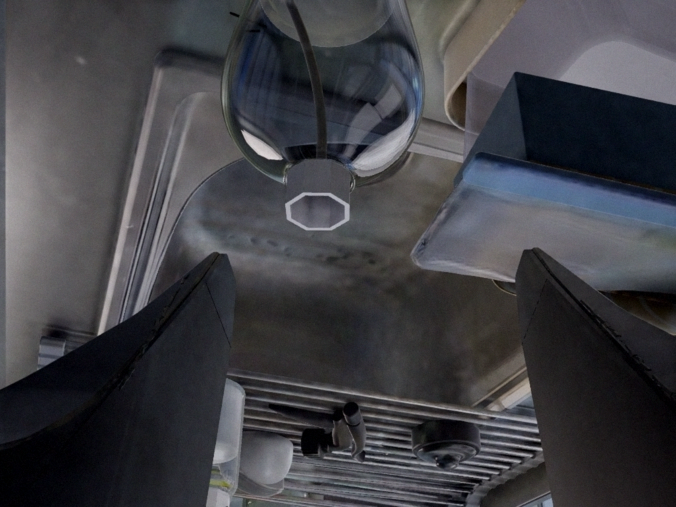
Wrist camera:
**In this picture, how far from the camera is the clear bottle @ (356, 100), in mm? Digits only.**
234

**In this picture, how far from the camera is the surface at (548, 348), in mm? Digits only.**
127

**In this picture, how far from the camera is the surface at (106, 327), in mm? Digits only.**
536

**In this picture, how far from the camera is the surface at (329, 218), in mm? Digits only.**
247

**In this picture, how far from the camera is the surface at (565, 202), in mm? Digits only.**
227

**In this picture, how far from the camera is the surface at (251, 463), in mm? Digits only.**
680

